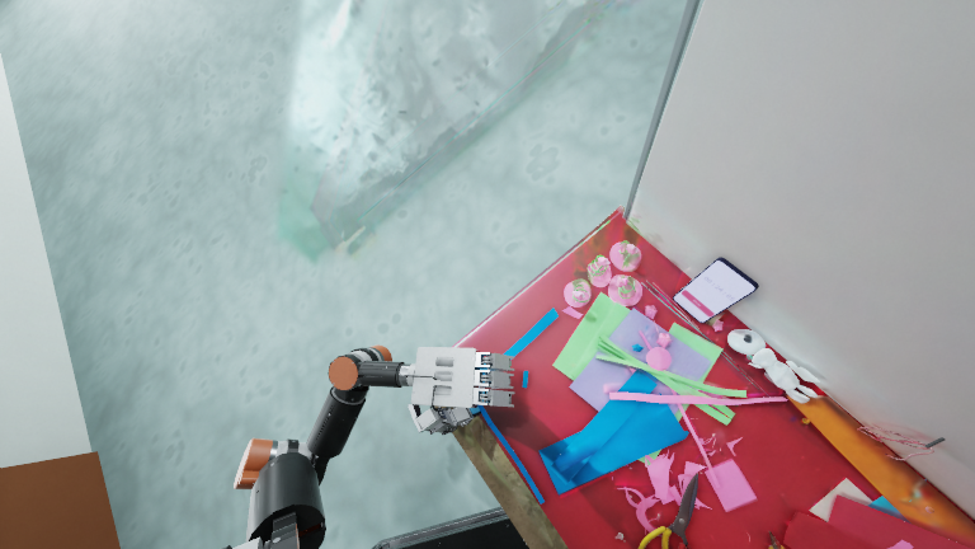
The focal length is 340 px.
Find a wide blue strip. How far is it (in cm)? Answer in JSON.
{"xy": [583, 450], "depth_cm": 66.4}
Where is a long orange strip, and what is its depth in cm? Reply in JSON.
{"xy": [877, 465], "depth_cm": 55.3}
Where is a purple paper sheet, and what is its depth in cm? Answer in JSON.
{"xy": [630, 333], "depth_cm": 69.9}
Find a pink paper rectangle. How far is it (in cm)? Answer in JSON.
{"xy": [735, 498], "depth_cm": 59.2}
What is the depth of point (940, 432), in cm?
44.9
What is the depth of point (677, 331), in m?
0.680
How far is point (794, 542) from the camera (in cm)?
55.8
